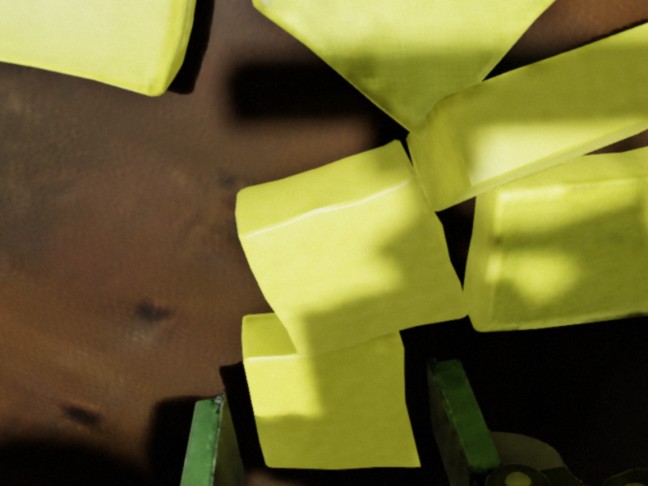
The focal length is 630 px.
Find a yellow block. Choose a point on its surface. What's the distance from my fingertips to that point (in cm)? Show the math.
Where the fingertips would meet: pixel (332, 406), depth ≈ 16.0 cm
Yellow block: pixel (342, 222), depth ≈ 13.2 cm
Forward = object depth − fingertip depth = 13.2 − 16.0 = -2.8 cm
Right of the fingertips ≈ 0.2 cm
Down from the fingertips ≈ -4.7 cm
Total distance = √(forward² + right² + down²) = √((-2.8)² + 0.2² + (-4.7)²) = 5.5 cm
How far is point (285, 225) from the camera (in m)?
0.13
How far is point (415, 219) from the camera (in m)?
0.13
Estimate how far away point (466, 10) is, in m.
0.11
